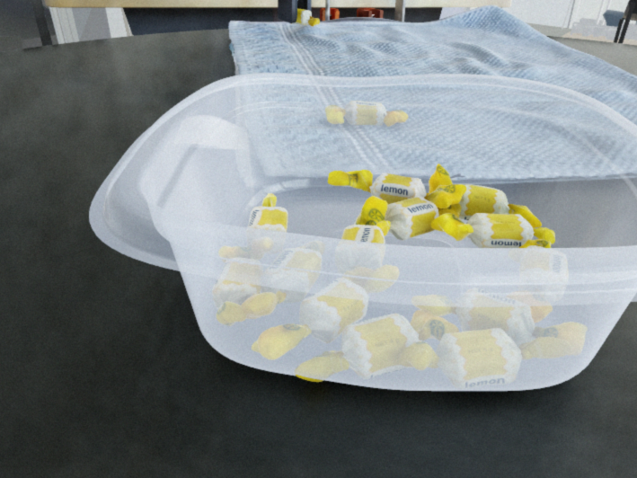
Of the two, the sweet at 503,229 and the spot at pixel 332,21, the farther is the spot at pixel 332,21.
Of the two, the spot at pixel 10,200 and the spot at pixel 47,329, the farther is the spot at pixel 10,200.
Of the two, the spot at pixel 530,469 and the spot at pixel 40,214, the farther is the spot at pixel 40,214.
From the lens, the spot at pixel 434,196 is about 23 centimetres away.
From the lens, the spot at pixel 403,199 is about 24 centimetres away.
